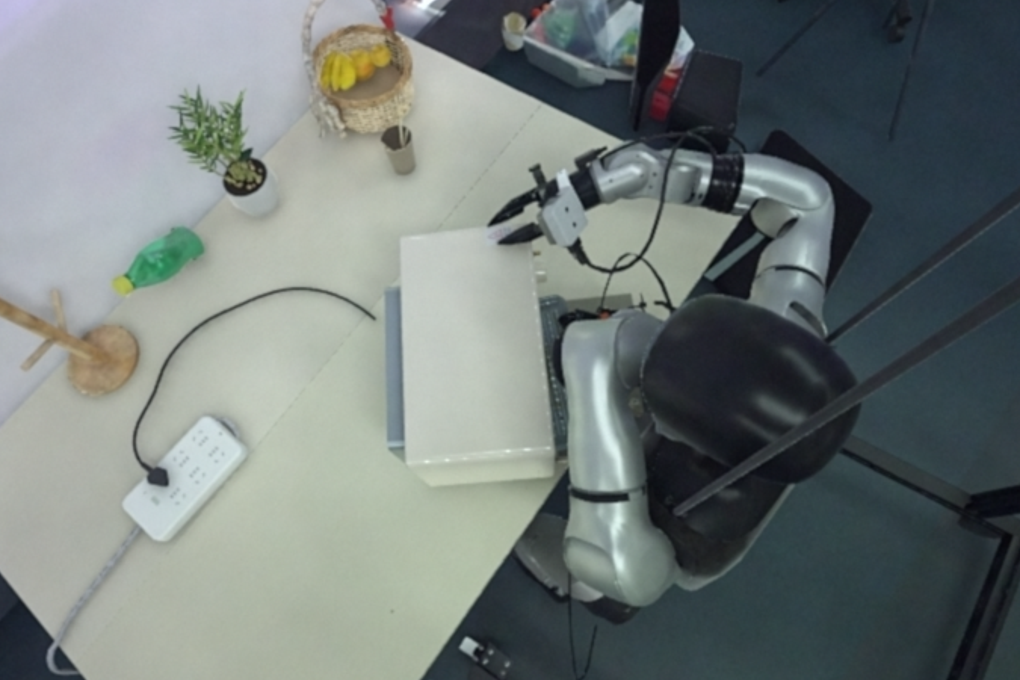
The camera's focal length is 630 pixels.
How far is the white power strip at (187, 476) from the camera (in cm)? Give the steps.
Real size ≈ 9.1 cm
Opposite edges: (166, 456), (209, 497)
Size in pixels = √((209 − 166)² + (497 − 456)²) = 59 px
Depth = focal length × real size / size in pixels = 630 × 9.1 / 59 = 97.2 cm
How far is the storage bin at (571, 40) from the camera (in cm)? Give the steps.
Real size ≈ 32.0 cm
Opposite edges: (506, 45), (607, 33)
Size in pixels = √((607 − 506)² + (45 − 33)²) = 102 px
Depth = focal length × real size / size in pixels = 630 × 32.0 / 102 = 197.6 cm
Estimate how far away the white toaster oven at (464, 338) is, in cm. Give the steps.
Real size ≈ 32.4 cm
Opposite edges: (452, 231), (481, 481)
Size in pixels = √((481 − 452)² + (481 − 231)²) = 252 px
Depth = focal length × real size / size in pixels = 630 × 32.4 / 252 = 81.0 cm
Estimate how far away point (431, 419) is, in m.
0.737
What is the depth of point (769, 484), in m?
0.535
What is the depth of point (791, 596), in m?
1.472
